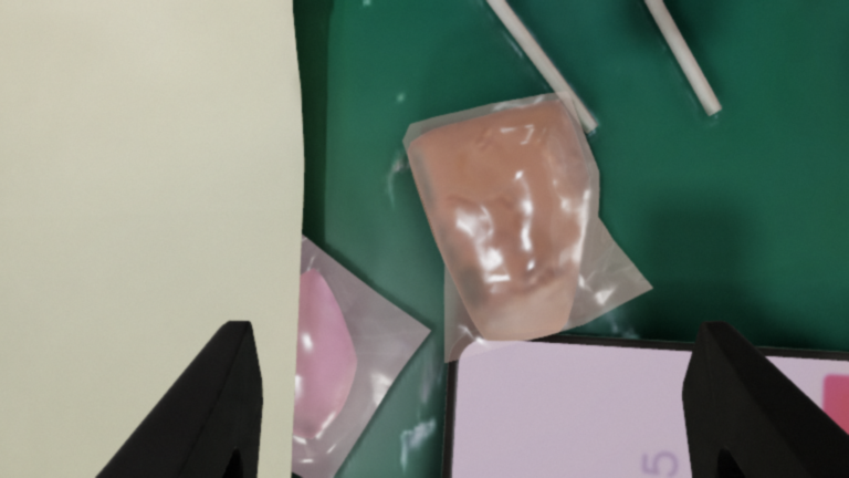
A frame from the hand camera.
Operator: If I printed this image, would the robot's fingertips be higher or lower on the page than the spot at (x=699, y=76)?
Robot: lower
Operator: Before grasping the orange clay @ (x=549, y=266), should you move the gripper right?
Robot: yep
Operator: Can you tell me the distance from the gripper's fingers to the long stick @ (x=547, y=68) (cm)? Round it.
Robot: 18cm
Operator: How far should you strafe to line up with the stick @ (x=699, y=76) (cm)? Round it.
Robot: right: 8cm
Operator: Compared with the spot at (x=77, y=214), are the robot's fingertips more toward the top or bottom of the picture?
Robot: bottom
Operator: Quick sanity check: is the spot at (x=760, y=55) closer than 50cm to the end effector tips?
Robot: yep
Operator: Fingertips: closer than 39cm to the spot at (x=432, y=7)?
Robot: yep
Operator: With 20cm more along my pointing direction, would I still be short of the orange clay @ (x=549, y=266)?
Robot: nope
